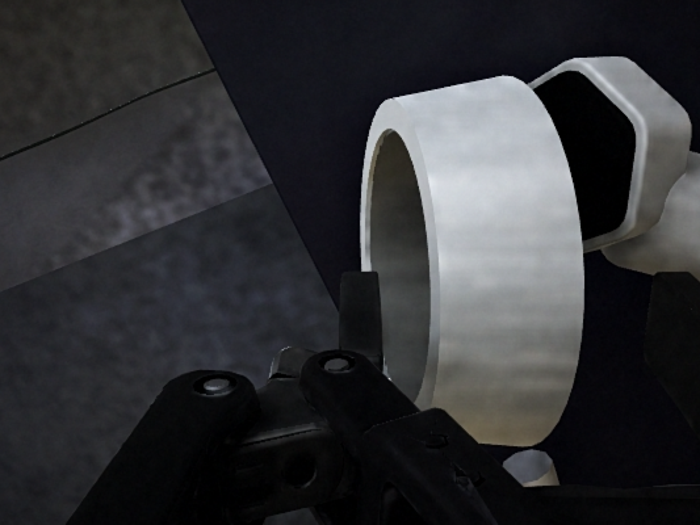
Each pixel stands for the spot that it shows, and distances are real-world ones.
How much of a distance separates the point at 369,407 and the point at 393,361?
0.351 ft

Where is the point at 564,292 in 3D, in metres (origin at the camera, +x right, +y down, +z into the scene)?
(0.042, 0.006, 0.154)

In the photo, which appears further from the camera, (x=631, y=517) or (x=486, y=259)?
(x=486, y=259)

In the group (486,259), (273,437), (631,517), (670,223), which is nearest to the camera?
(631,517)

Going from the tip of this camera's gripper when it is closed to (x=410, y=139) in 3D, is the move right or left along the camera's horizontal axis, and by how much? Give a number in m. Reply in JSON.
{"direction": "left", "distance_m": 0.021}

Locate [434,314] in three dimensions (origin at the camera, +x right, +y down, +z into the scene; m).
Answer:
(0.017, 0.011, 0.159)

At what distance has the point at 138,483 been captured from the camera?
0.309 ft

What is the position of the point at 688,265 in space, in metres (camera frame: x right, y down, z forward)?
(0.085, 0.001, 0.195)

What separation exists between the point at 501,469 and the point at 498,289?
0.221 feet

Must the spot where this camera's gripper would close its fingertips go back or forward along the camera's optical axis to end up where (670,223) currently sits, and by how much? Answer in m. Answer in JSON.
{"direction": "forward", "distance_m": 0.019}

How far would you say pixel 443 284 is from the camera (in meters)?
0.153

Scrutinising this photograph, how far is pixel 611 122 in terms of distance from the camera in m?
0.183

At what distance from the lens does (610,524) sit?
9.1 centimetres

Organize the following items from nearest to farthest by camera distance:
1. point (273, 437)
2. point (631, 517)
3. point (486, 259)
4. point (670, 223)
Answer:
point (631, 517) < point (273, 437) < point (486, 259) < point (670, 223)

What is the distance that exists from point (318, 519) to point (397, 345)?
101mm

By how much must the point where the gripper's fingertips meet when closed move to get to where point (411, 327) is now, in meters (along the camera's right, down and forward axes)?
(-0.016, 0.010, 0.054)

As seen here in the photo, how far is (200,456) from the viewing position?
101mm

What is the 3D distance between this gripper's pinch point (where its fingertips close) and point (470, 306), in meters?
0.020

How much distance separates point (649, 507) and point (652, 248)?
112mm

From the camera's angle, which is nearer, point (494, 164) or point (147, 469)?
point (147, 469)

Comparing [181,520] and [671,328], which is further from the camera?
[671,328]

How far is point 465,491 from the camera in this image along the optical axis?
0.086 m

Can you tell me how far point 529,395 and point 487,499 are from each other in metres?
0.081

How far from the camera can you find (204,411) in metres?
0.108

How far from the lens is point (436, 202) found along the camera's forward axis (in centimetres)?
15.5

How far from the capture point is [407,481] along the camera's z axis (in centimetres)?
9.2
